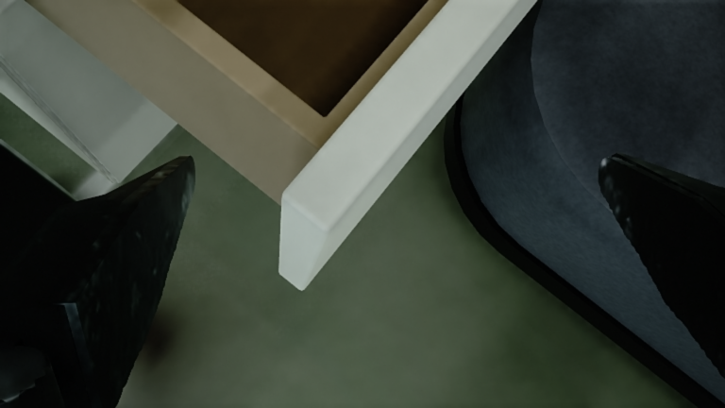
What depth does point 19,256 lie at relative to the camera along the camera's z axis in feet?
0.268

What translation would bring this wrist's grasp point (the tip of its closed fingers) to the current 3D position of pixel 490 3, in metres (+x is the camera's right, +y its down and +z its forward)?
(0.031, -0.050, 0.049)

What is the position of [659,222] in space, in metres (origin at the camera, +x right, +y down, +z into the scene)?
(0.052, 0.003, 0.108)

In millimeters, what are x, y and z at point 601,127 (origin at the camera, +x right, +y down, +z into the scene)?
(190, -60, 484)

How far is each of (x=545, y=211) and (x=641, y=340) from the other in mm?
201

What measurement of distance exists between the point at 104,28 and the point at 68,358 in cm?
21.6

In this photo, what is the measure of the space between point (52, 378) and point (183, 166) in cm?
5.8

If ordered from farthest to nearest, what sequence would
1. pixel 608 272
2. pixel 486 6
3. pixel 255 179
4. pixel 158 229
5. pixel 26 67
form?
pixel 608 272 > pixel 26 67 > pixel 255 179 > pixel 486 6 > pixel 158 229

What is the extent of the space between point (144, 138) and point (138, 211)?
55.9 centimetres

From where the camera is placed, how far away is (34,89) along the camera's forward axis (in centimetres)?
41.2

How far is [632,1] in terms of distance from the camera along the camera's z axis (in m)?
0.511

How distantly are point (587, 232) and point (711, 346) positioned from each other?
0.441 meters

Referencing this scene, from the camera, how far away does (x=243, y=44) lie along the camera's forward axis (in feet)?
1.053

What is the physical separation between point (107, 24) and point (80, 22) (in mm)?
38

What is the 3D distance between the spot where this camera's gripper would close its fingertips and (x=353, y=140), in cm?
3.5

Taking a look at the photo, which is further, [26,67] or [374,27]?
[26,67]

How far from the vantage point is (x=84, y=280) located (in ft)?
0.250

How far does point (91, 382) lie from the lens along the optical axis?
0.078 meters

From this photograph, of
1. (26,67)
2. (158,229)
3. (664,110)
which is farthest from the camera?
(664,110)

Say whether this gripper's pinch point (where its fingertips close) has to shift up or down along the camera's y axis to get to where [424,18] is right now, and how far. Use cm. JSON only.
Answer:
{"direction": "up", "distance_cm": 5.4}

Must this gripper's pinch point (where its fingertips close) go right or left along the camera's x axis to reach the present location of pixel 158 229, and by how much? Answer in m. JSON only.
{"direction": "left", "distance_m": 0.043}

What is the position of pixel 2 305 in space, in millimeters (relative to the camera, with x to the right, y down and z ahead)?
(-43, 12, 72)

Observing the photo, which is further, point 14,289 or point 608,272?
point 608,272

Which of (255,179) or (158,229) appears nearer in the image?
(158,229)

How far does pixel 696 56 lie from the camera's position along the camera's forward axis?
50.1 cm

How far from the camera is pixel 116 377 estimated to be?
0.278ft

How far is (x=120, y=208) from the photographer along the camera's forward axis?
9.3cm
